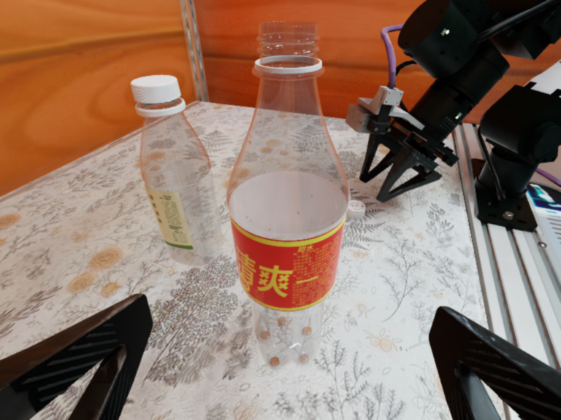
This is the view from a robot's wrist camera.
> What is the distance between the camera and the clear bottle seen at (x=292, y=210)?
Estimated at 0.138 meters.
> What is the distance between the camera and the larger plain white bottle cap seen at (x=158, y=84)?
Estimated at 0.238 meters.
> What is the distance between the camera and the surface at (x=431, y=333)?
Estimated at 0.090 meters.
